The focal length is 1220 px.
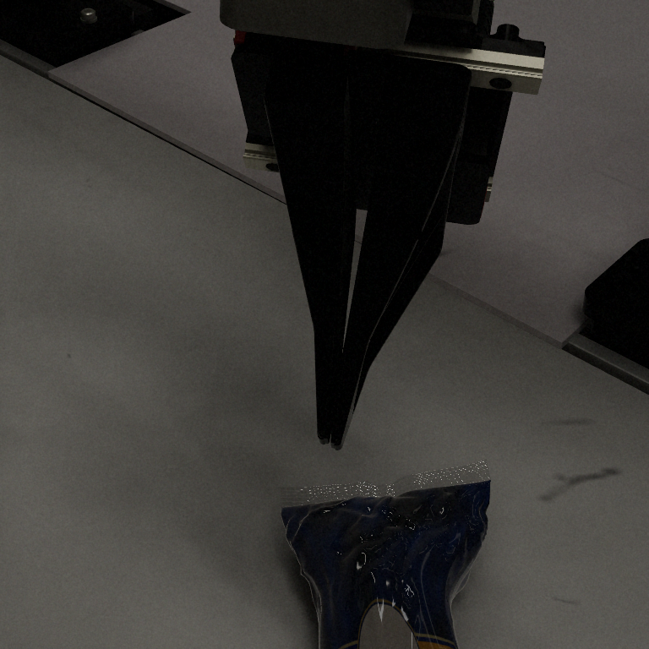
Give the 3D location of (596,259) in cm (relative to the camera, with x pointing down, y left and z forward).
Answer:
(-3.6, -14.9, 67.0)

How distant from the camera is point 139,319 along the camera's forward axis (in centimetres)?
63.1

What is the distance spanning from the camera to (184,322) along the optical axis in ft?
2.064

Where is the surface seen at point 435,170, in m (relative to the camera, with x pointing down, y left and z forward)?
(-0.040, -0.029, 0.317)

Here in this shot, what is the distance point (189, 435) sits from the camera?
1.855 feet

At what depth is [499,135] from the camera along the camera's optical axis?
1.168ft

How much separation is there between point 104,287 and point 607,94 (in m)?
0.373

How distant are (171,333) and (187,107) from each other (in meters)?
0.222

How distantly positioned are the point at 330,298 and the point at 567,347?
0.301 metres

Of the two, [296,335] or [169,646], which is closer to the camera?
[169,646]

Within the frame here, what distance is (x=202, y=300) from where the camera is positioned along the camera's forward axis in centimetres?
64.4

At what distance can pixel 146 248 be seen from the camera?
26.70 inches

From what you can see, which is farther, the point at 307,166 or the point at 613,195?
the point at 613,195

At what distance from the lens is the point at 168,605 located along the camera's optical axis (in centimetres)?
49.1

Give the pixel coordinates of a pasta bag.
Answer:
(359, 582)

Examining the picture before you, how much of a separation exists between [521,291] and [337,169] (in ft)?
1.113

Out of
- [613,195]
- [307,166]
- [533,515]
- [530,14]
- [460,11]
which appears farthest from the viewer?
[530,14]

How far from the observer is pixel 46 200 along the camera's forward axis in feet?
2.341
